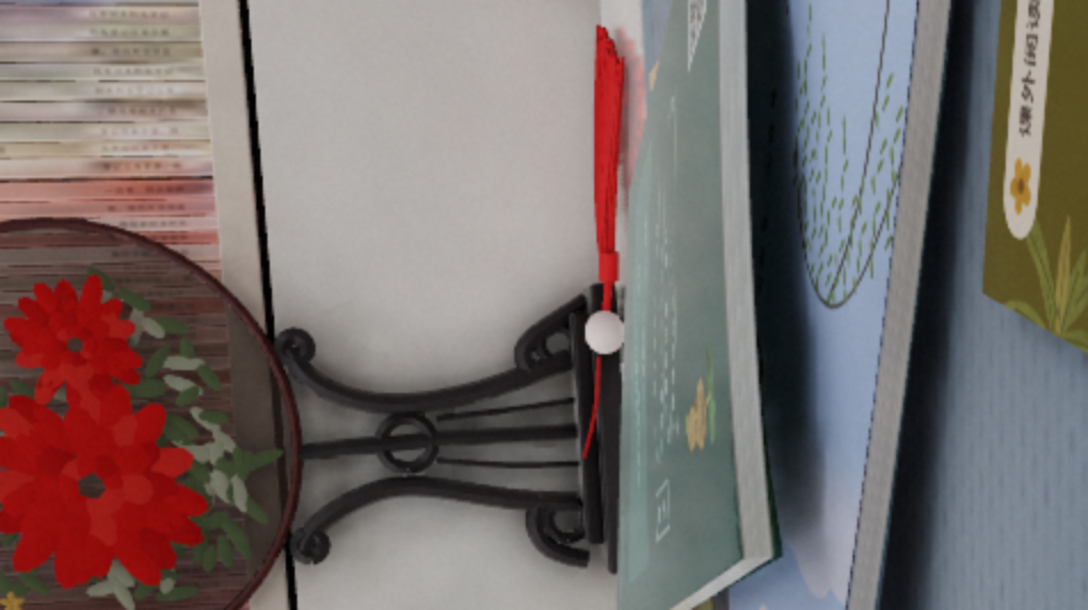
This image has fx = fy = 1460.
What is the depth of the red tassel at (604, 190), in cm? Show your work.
True span ≈ 15.7 cm
Edges: (604, 27), (604, 353)
Span in pixels = 353 - 27 = 326 px
Distance = focal length * true span / span in pixels = 1460 * 15.7 / 326 = 70.3 cm
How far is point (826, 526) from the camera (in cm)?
30.6
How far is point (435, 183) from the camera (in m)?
0.763
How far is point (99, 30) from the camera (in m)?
0.737
